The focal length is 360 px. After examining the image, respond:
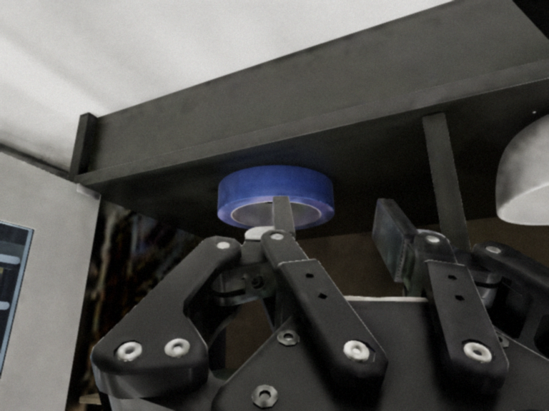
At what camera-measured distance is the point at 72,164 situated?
339 mm

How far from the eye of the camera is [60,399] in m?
0.28

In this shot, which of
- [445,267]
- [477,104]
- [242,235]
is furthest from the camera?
[242,235]

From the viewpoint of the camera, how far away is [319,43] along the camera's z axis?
0.27 meters

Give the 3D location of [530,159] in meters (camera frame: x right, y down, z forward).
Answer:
(0.148, -0.027, 0.211)

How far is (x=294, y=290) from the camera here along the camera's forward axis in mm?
93

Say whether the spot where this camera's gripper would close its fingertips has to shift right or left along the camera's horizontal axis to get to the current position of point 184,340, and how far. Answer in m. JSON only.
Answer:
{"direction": "left", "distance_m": 0.047}

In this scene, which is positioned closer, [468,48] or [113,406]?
[113,406]

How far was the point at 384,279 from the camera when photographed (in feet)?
1.49

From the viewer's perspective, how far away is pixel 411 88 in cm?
23.2

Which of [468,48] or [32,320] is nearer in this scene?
[468,48]

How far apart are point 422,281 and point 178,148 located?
240mm

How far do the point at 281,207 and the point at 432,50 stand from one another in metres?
0.16

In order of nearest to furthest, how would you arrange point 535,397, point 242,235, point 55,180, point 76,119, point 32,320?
1. point 535,397
2. point 32,320
3. point 55,180
4. point 76,119
5. point 242,235

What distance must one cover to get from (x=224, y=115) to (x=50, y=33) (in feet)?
0.44

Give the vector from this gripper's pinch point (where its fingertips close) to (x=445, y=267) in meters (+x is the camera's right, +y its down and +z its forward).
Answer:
(0.022, 0.013, -0.070)

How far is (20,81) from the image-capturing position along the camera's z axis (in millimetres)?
310

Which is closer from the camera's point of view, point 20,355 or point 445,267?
point 445,267

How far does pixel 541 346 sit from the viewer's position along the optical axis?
0.11m

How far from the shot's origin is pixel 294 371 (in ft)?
0.26

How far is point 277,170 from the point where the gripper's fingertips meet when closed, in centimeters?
11.6

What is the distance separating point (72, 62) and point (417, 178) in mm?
298

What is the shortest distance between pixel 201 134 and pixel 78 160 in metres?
0.13

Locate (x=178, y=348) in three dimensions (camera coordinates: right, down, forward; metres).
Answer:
(-0.021, 0.032, 0.080)

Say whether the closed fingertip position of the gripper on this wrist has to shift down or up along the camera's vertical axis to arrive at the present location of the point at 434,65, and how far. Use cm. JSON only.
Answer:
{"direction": "up", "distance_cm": 9.3}

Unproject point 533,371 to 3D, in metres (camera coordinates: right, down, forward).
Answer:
(0.057, 0.036, 0.080)

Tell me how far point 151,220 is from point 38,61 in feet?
0.61
